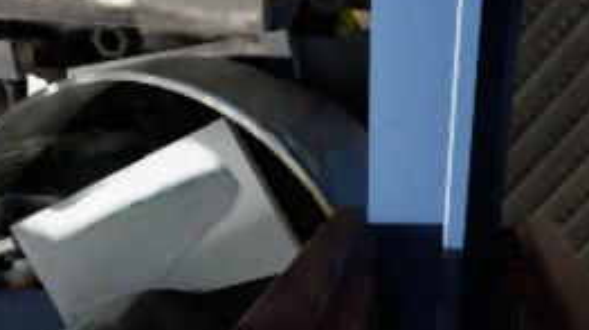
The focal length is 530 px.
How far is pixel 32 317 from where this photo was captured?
16.4 cm

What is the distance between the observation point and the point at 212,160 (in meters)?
0.13

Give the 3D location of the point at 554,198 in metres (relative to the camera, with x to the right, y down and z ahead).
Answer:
(0.095, 0.012, 0.178)

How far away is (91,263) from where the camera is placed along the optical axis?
0.14m

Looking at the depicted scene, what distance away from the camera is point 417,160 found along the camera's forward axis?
0.06 metres

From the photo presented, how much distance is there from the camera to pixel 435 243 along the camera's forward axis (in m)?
0.06

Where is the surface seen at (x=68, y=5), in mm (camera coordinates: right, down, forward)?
(-44, -31, 132)

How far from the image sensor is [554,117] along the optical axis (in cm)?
17.4

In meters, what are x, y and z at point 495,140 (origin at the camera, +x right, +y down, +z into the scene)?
(0.025, -0.003, 0.062)

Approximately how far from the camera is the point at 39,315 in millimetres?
165

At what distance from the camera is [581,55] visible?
168mm

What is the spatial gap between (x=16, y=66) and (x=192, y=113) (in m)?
0.04

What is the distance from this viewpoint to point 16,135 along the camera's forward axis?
127mm
